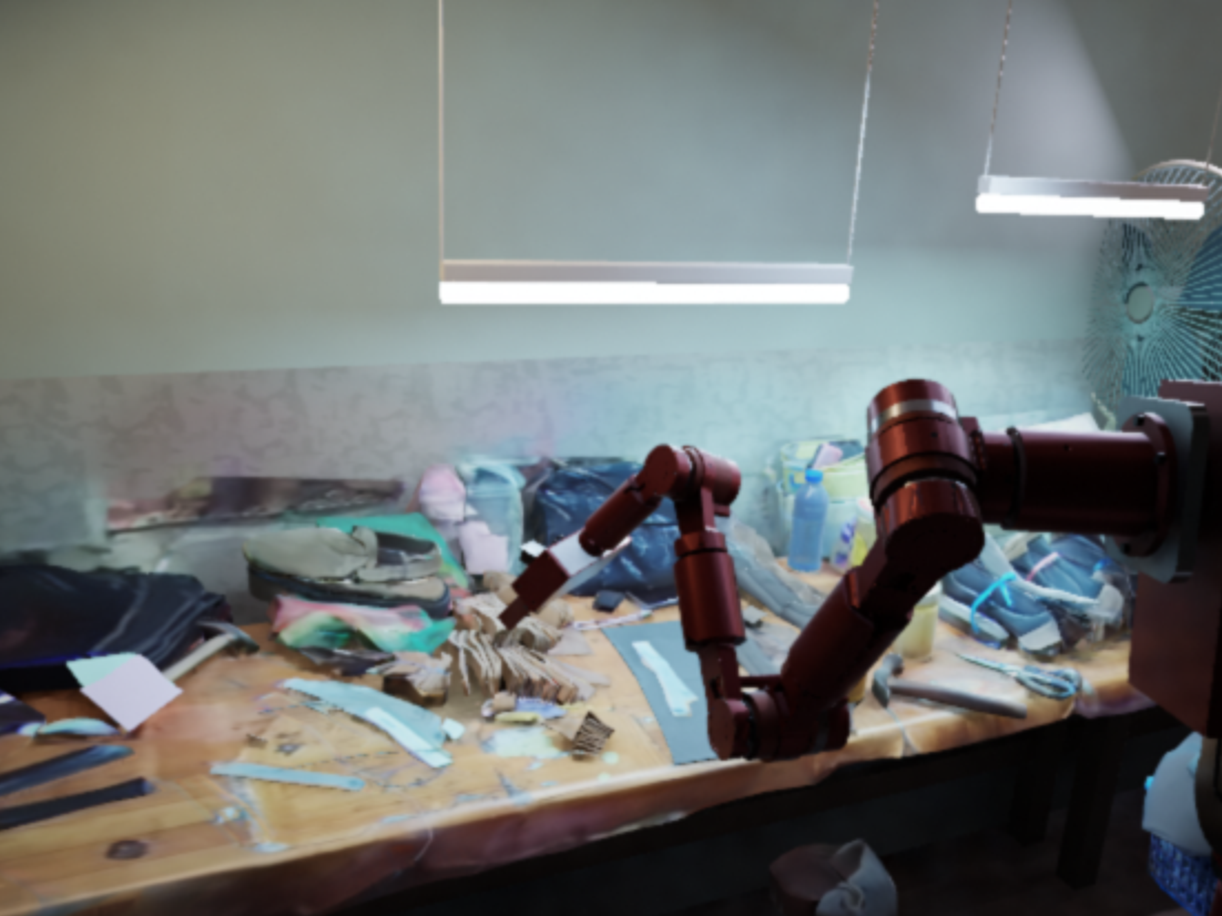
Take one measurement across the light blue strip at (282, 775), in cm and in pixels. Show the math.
True size ≈ 18.4 cm
Opposite edges: (215, 766), (363, 786)
Size in pixels = √((363 - 215)² + (786 - 766)²) = 149 px
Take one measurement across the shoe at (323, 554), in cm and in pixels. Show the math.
True size ≈ 28.4 cm
Opposite edges: (243, 554), (441, 554)
Size in pixels = 441 - 243 = 198 px
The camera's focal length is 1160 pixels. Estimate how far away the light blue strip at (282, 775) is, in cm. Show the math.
Distance = focal length × true size / size in pixels = 1160 × 18.4 / 149 = 143.2 cm
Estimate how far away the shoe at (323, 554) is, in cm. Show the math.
Distance = focal length × true size / size in pixels = 1160 × 28.4 / 198 = 166.4 cm
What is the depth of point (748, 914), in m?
2.31
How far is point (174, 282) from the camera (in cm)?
166.0
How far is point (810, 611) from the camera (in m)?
1.88
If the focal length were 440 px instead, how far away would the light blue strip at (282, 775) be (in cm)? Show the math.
Distance = focal length × true size / size in pixels = 440 × 18.4 / 149 = 54.3 cm
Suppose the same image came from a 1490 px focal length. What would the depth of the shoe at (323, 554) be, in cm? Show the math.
Distance = focal length × true size / size in pixels = 1490 × 28.4 / 198 = 213.7 cm
